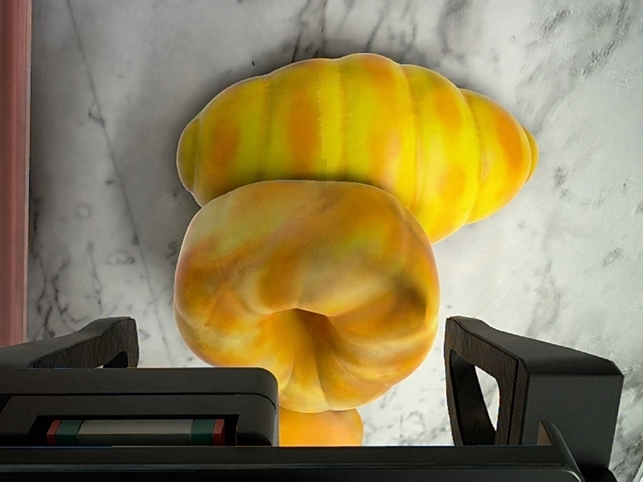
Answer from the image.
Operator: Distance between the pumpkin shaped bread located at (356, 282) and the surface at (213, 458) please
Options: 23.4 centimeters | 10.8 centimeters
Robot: 10.8 centimeters
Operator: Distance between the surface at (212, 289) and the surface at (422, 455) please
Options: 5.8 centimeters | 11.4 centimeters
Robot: 11.4 centimeters
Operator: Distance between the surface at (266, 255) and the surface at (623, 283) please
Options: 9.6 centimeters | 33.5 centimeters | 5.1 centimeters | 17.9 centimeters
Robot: 17.9 centimeters
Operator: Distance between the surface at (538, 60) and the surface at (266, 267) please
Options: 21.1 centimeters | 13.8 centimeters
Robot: 13.8 centimeters
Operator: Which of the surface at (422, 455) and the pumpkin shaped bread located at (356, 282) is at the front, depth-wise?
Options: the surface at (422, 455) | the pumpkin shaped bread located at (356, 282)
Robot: the surface at (422, 455)
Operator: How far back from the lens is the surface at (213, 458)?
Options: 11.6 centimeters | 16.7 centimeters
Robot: 11.6 centimeters
